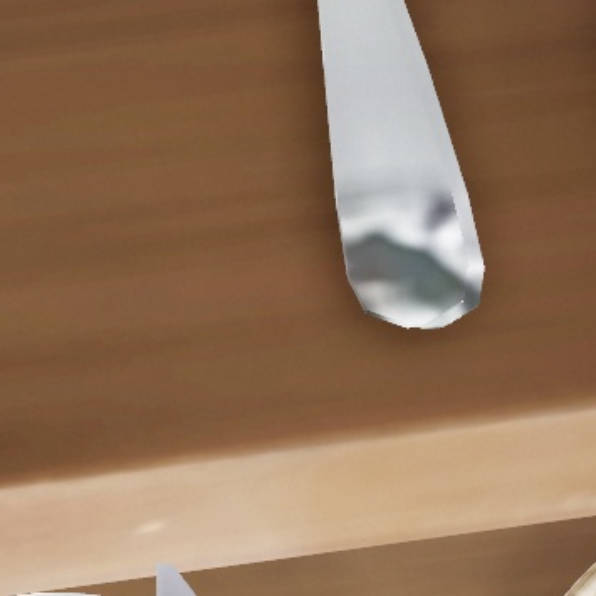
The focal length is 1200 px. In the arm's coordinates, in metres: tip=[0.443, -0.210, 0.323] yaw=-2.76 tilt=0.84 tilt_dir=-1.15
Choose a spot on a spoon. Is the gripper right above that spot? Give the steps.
Spoon: at (383, 69)
Where the gripper would land: below the image
Error right in the image ≈ 0.047 m
Error up in the image ≈ 0.092 m
Image right, in the arm's axes = (cos(yaw), sin(yaw)) = (cos(-2.76), sin(-2.76)) = (-0.928, -0.372)
Image up, in the arm's axes = (-sin(yaw), cos(yaw)) = (0.372, -0.928)
Move = error right × image right + error up × image up = 0.047 × (-0.928, -0.372) + 0.092 × (0.372, -0.928) = (-0.009, -0.103) m
Target = tip + move = (0.443, -0.210) + (-0.009, -0.103) = (0.434, -0.313) m
Distance to move = √((-0.009)² + (-0.103)²) = 0.103 m
Lined up (within 0.02 m)? 0.103 ≥ 0.02, so no
